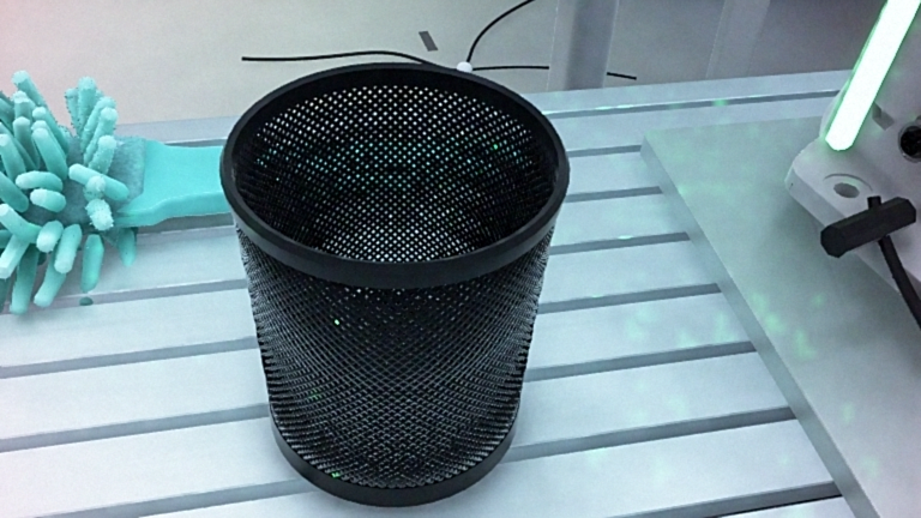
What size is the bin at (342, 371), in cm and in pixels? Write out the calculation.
Real size: about 12.4 cm
Edges: (372, 62), (460, 491)
Size in pixels = sqrt((460 - 372)^2 + (491 - 62)^2) = 438 px
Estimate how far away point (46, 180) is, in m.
0.322
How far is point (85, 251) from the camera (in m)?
0.334
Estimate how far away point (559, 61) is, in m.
0.848
